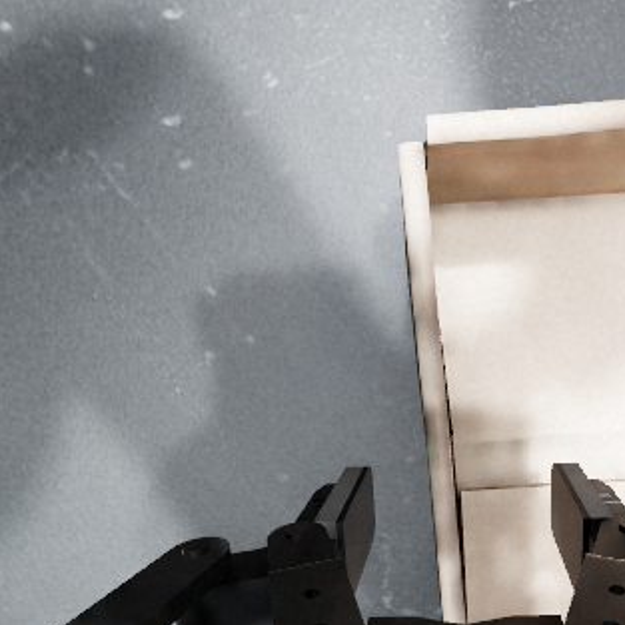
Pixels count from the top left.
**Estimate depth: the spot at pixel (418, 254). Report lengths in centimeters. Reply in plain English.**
In camera coordinates, the spot at pixel (418, 254) has a depth of 11.6 centimeters.

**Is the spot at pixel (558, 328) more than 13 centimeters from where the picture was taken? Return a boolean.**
True

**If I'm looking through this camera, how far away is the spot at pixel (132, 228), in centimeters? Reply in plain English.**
The spot at pixel (132, 228) lies at roughly 24.2 centimeters from the camera.

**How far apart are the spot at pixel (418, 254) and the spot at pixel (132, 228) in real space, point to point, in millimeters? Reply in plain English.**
Straight-line distance, the spot at pixel (418, 254) to the spot at pixel (132, 228): 154 millimeters.

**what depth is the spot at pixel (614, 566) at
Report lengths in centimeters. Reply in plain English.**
From the viewpoint of this photo, the spot at pixel (614, 566) is 7.1 centimeters away.

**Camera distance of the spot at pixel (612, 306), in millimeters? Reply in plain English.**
The spot at pixel (612, 306) has a depth from the camera of 184 millimeters.

